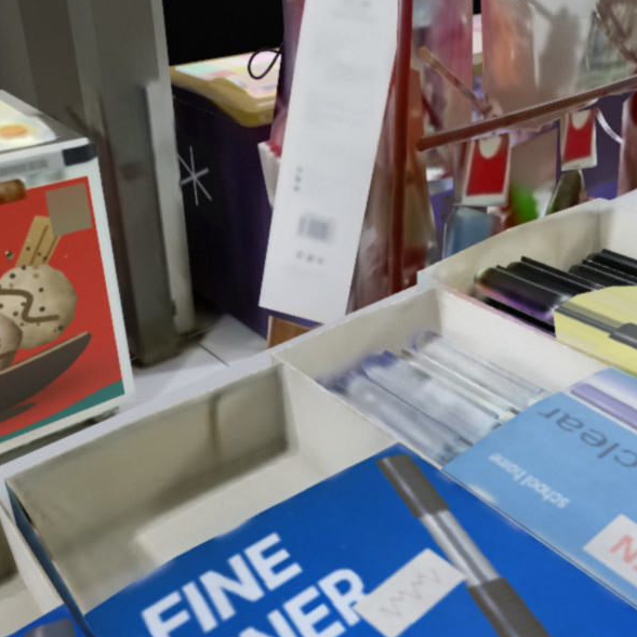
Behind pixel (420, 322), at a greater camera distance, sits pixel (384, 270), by 304 mm.
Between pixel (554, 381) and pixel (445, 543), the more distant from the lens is pixel (554, 381).
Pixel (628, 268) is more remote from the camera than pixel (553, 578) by 145 mm.
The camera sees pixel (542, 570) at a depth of 144 mm.
